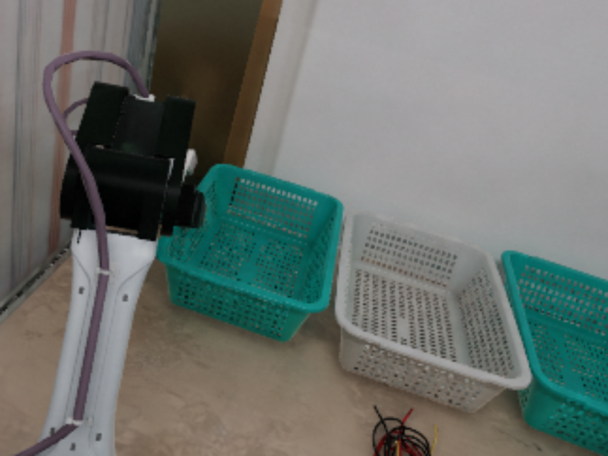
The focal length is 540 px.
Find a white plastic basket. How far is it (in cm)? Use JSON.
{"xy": [467, 272], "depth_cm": 99.0}
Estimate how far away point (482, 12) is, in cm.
95.8
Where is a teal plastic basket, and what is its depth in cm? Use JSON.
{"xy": [326, 208], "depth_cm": 104.6}
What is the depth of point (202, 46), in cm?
252.7
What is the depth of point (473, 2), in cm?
95.7
